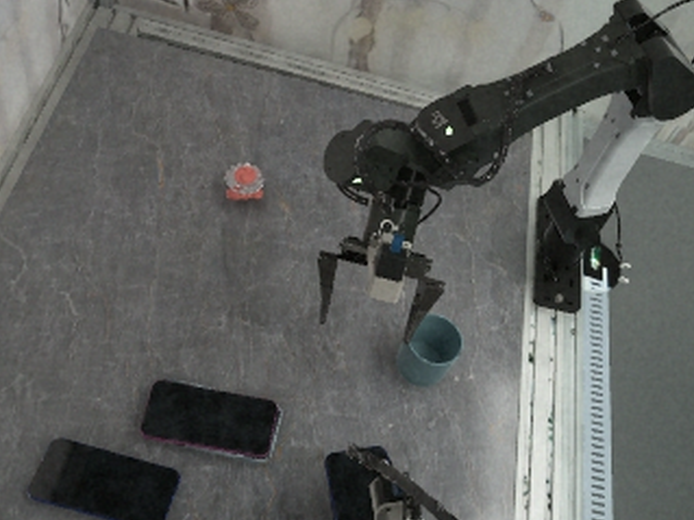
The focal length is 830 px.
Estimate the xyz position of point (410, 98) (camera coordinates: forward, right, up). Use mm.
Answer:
(1388, 106, 269)

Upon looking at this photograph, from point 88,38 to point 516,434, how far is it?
87.4 centimetres

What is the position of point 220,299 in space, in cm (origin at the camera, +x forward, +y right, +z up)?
(109.2, -16.2, -5.0)

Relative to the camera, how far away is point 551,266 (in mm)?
1201

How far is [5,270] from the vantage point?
3.481 ft

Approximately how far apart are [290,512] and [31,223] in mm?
500

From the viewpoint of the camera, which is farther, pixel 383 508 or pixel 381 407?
pixel 381 407

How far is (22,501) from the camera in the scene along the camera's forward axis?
915 mm

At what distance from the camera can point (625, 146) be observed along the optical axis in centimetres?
97.5

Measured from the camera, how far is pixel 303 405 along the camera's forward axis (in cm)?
103.0

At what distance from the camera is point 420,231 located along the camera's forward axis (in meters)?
1.21

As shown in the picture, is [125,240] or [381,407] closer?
[381,407]

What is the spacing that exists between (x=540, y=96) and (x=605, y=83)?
0.07 metres

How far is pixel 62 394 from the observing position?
0.99 meters

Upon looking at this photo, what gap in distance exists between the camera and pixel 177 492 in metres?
0.95

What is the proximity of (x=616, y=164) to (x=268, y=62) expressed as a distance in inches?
24.23

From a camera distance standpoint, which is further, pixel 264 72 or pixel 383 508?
pixel 264 72
